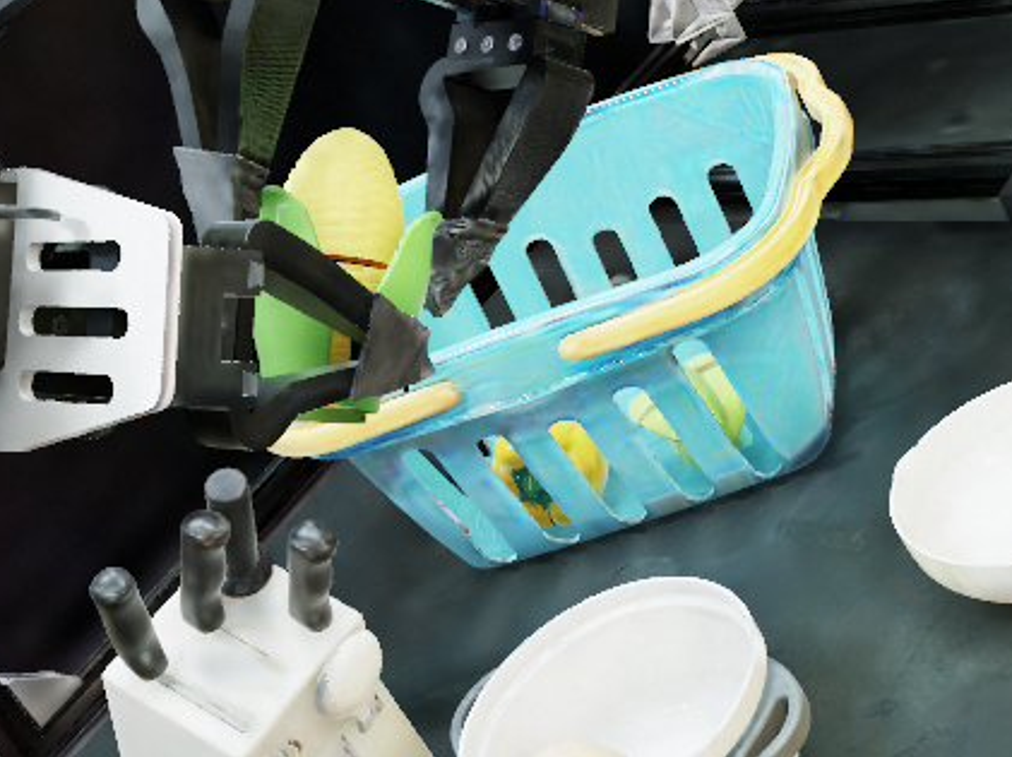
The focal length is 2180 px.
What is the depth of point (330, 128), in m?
1.15
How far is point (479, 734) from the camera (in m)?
0.79
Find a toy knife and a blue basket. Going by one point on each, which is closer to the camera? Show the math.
Toy knife: at (138, 647), depth: about 74.7 cm
Blue basket: at (542, 368), depth: about 85.6 cm
Depths: 74.7 < 85.6
Closer: toy knife
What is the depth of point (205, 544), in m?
0.74
